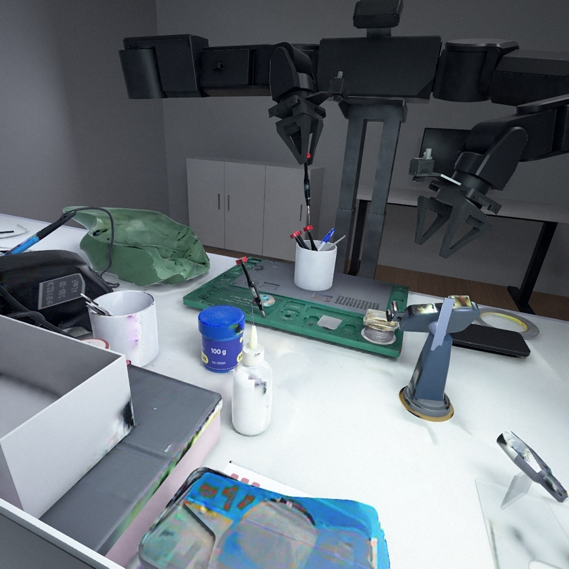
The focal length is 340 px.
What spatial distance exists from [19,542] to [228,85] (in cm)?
71.9

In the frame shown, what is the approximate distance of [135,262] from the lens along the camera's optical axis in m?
0.722

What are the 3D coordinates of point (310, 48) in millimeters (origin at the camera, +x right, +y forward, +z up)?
(60, 804, 553)

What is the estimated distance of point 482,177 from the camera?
0.488 meters

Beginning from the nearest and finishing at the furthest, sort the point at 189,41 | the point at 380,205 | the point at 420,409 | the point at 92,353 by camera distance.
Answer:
the point at 92,353 → the point at 420,409 → the point at 189,41 → the point at 380,205

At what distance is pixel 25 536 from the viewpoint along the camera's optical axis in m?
0.186

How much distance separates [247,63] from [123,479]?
69.0cm

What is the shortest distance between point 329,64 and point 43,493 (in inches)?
35.53

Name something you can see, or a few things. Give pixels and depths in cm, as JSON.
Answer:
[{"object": "dark blue-grey phone holder", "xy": [429, 398], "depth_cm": 43.6}, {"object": "green plastic bag", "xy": [177, 251], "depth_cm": 77.9}, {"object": "blue flux jar", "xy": [220, 357], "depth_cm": 47.1}, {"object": "dark grey flat box", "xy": [115, 498], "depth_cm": 24.3}]

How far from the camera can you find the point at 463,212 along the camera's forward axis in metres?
0.483

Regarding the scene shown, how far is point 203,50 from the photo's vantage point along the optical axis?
67.1 centimetres

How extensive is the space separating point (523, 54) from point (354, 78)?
326mm

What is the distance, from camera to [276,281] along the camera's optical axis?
743 mm

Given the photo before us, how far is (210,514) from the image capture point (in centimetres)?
24.4

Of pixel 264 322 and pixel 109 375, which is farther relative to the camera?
pixel 264 322

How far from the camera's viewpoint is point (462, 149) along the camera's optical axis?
0.539m

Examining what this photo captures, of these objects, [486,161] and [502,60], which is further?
[502,60]

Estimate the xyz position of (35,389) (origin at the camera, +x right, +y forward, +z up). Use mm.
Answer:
(-243, 335, -102)
